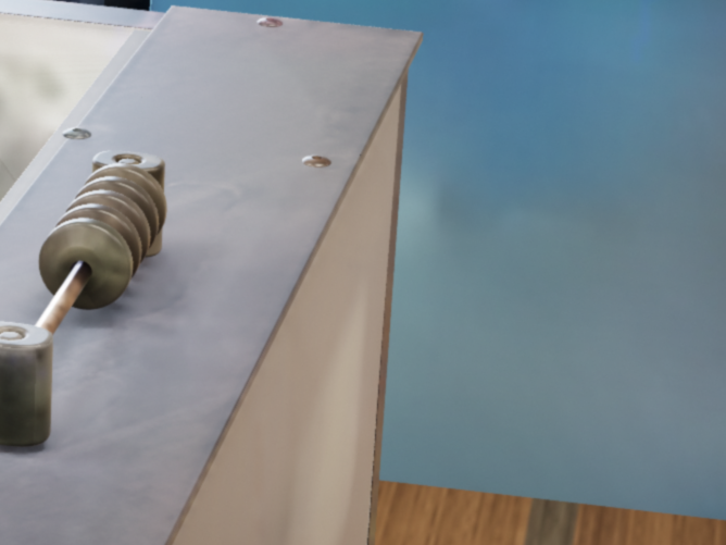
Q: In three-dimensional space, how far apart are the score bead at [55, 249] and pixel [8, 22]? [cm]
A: about 34.9 cm
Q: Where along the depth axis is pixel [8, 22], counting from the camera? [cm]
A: about 130.9 cm
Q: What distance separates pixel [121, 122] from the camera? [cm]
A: about 117.6 cm
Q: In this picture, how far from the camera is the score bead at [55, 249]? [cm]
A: about 98.0 cm
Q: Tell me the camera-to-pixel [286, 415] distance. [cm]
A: about 106.3 cm
